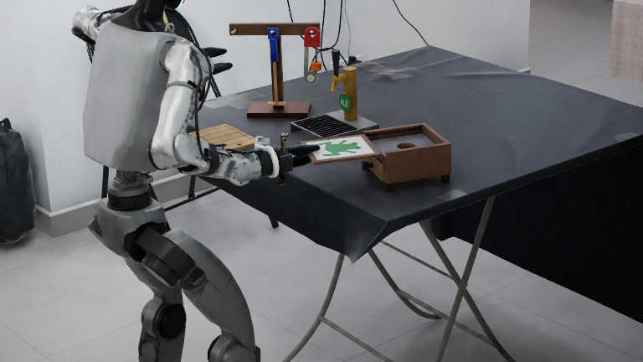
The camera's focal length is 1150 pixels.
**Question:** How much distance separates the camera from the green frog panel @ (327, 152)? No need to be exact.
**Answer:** 2.4 meters.

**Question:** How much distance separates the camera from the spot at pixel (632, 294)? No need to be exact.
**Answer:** 3.0 meters.

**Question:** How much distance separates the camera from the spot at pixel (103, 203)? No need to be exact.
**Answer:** 2.4 meters.

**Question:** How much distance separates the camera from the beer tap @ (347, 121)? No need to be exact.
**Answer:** 2.7 meters.

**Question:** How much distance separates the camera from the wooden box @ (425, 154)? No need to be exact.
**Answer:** 2.4 meters.

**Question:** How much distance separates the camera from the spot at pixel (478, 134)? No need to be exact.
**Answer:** 2.7 meters.

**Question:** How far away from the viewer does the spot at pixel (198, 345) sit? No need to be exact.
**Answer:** 3.3 meters.

